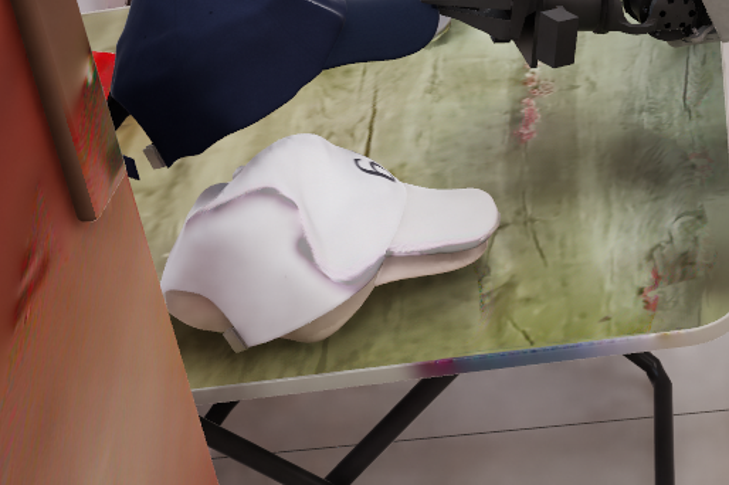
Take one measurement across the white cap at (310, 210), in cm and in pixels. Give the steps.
Real span ≈ 14.7 cm
Edge pixels: (278, 140), (350, 296)
Span in the image = √((350 - 278)² + (296 - 140)²) = 172 px
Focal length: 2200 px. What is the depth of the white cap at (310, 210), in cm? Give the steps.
Distance = focal length · real span / span in the image = 2200 · 14.7 / 172 = 188.0 cm
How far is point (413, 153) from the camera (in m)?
2.078
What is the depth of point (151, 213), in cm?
207.5
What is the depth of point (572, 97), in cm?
211.7
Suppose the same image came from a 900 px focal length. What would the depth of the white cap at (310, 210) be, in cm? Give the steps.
Distance = focal length · real span / span in the image = 900 · 14.7 / 172 = 76.9 cm
